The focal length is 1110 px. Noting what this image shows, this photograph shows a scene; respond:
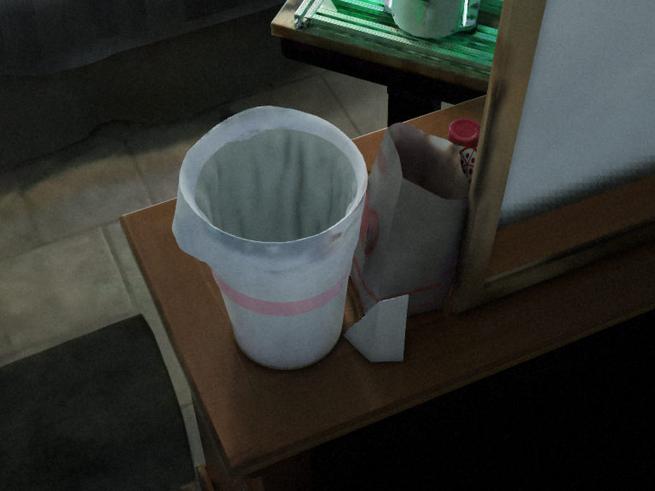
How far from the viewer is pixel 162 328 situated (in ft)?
9.026

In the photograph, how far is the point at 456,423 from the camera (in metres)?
1.737

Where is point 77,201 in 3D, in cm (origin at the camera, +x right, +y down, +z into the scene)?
(-67.7, -11.9, 302.4)

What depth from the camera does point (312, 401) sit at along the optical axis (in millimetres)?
1578

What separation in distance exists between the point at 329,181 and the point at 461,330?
32.0 centimetres

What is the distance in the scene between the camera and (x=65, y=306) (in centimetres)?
280.0

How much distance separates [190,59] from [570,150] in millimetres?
1775

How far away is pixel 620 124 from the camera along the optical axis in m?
1.461

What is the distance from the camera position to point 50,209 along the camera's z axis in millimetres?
3008

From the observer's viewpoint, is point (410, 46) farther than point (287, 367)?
Yes

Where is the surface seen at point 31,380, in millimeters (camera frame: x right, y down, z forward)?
(-703, 321, 2654)

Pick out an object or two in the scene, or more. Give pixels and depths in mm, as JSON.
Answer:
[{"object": "white block", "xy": [380, 341], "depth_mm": 1593}, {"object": "white bin", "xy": [292, 181], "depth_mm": 1544}]

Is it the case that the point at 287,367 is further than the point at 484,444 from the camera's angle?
No

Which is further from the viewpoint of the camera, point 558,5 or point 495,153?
point 495,153

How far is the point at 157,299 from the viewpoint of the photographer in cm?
169.9

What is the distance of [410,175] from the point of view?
5.253 feet

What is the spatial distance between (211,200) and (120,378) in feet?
4.136

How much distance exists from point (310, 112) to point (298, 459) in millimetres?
1764
